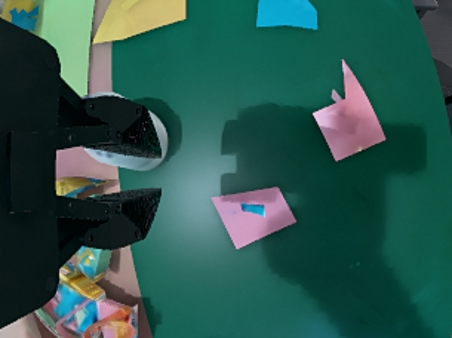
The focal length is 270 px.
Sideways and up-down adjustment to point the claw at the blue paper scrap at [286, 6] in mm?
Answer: Right: 103 mm / up: 195 mm.
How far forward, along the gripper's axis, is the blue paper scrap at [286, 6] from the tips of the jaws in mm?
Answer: 94 mm.
